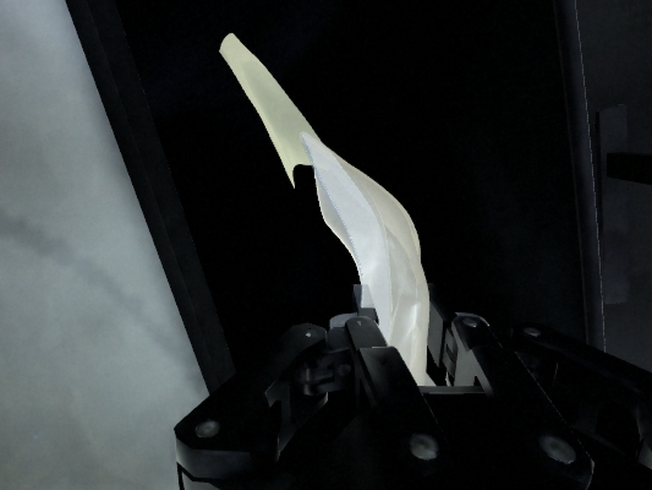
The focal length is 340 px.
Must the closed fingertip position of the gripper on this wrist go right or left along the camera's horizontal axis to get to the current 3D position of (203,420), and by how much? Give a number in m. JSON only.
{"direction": "left", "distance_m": 0.061}

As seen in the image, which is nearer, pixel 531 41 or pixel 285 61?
pixel 531 41

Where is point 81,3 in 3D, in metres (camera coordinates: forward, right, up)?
(0.122, -0.089, 0.087)

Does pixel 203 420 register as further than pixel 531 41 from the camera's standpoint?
No

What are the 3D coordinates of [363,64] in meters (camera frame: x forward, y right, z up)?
(0.427, 0.046, 0.223)

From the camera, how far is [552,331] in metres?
0.118

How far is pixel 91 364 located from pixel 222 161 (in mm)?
428

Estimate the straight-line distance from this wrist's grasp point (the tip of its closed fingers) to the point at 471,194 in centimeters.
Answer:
24.2

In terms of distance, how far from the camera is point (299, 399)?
0.388ft

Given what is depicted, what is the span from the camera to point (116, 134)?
0.135 meters

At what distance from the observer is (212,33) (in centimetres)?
25.0

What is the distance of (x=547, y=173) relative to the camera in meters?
0.163

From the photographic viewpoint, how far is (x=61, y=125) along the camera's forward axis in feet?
0.375

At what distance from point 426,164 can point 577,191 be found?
0.320 m

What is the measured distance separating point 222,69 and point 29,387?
31.7cm

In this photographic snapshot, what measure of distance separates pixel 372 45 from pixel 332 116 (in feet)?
0.310

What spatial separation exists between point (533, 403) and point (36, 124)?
15.9 centimetres

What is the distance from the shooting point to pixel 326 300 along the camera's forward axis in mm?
532

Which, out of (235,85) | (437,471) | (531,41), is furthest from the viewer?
(235,85)

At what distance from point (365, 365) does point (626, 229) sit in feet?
4.732

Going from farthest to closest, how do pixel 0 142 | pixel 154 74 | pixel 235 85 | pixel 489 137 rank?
1. pixel 235 85
2. pixel 154 74
3. pixel 489 137
4. pixel 0 142

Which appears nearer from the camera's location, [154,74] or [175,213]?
[175,213]

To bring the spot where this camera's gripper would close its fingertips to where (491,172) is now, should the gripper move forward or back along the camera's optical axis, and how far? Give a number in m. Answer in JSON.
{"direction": "forward", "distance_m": 0.095}

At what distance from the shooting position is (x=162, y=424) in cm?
13.5

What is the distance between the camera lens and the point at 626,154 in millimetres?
1008

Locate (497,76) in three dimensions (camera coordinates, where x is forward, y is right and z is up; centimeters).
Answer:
(20.3, 9.9, 9.8)

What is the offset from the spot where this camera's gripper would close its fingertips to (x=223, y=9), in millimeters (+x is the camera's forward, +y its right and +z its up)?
(50, -98, 180)
